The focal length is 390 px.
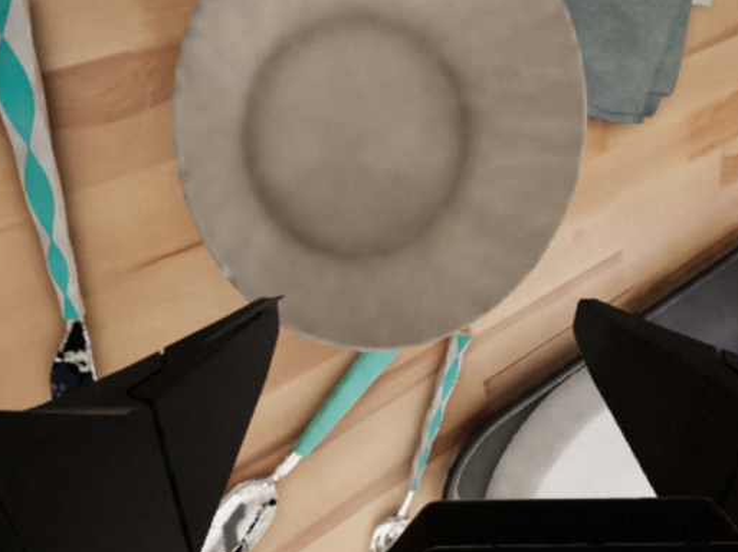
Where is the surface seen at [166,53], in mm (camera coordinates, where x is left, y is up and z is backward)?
(82, 92, -159)

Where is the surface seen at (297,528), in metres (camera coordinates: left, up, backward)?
(0.046, -0.167, -0.279)

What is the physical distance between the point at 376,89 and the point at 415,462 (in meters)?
0.249

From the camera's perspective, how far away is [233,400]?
85mm

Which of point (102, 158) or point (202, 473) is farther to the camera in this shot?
point (102, 158)

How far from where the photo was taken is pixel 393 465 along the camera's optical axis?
0.294m

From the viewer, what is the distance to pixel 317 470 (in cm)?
26.8

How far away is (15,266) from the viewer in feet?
0.553

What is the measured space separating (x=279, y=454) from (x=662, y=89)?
0.358 meters

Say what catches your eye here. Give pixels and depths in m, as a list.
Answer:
- beige bowl (304, 65): 0.173 m
- spoon (229, 531): 0.249 m
- fork (456, 351): 0.269 m

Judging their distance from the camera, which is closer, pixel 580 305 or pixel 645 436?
pixel 645 436

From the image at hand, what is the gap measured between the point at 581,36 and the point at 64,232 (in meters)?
0.288

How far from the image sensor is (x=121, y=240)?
0.586 ft

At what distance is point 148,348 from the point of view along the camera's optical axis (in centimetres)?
20.0

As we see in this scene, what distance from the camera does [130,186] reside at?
17.2 cm

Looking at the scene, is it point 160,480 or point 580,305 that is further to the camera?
point 580,305

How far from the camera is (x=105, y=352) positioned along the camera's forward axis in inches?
7.62

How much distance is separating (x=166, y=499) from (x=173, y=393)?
17 mm
